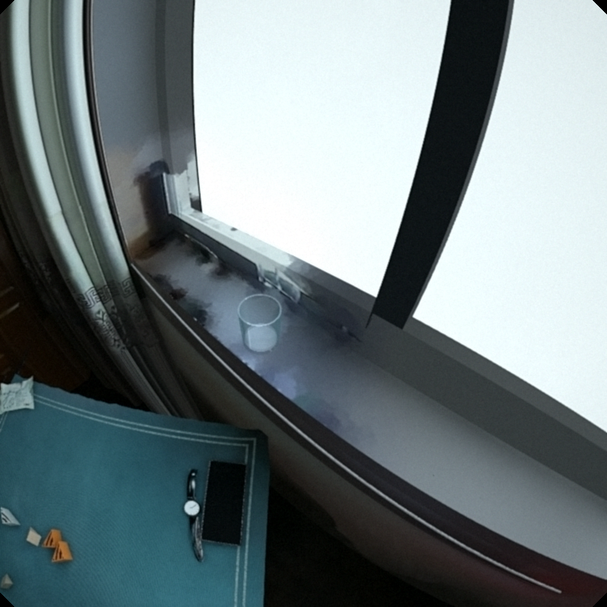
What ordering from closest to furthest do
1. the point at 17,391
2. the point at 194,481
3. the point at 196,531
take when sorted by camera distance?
the point at 196,531 < the point at 194,481 < the point at 17,391

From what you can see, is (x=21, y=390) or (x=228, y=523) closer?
(x=228, y=523)

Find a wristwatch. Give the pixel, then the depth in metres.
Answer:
[192,504], 0.430 metres

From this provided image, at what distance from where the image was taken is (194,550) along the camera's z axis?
0.366 meters

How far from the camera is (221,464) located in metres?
0.498

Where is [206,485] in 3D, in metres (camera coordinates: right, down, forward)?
(-0.187, 0.352, 0.461)

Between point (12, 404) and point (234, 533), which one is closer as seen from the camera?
point (234, 533)

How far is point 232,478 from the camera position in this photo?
0.480 m

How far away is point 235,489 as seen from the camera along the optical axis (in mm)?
465

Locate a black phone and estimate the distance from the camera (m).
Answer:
[216, 522], 0.412 m

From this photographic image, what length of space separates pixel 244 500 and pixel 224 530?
7.4 centimetres

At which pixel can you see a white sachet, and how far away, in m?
(9,396), 0.475 m

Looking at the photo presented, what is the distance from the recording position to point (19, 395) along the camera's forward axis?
48.7 centimetres

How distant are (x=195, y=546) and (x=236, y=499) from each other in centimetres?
13.1

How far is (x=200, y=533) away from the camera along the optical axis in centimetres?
39.0

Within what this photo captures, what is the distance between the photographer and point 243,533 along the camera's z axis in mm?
407

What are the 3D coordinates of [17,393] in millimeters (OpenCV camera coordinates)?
(-787, 249, 488)

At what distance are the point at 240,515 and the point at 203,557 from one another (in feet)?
0.384

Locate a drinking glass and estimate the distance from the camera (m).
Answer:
(257, 316), 0.422 m

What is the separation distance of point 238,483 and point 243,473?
22 millimetres

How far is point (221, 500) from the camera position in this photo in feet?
1.458
